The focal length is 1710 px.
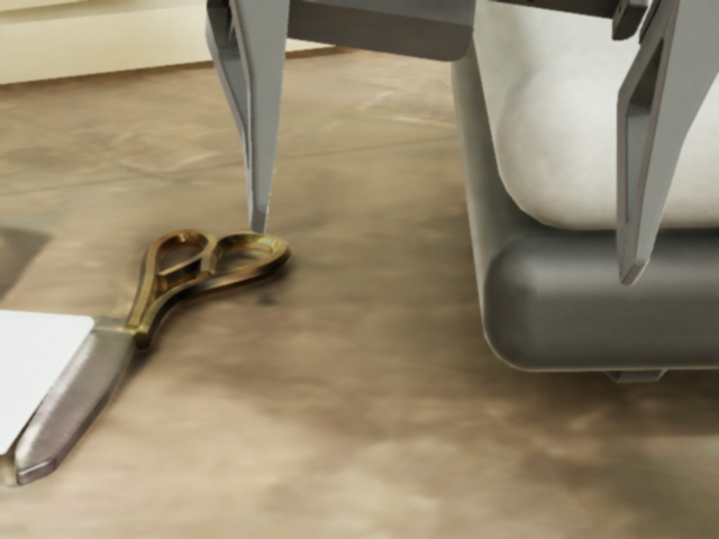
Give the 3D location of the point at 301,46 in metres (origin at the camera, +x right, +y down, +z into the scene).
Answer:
(-0.053, -0.203, 1.562)

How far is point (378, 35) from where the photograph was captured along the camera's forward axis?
471mm

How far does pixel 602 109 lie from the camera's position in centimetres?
77.6

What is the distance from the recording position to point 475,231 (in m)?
0.885

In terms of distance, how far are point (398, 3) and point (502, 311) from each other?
36.2cm

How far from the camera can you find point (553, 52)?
0.801 m

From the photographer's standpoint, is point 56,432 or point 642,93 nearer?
point 642,93

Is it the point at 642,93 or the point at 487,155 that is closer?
the point at 642,93

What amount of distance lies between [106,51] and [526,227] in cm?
75.9

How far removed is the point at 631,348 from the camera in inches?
31.77

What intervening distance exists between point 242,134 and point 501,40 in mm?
459

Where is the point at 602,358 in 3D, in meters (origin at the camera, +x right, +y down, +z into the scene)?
(0.115, 0.042, 0.811)

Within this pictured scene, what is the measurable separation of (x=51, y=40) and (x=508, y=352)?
30.64 inches

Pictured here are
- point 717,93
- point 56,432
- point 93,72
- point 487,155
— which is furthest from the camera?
point 93,72

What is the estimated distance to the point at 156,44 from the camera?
1508 mm

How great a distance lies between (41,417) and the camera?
2.900 feet

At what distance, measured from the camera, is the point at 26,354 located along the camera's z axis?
0.936 m
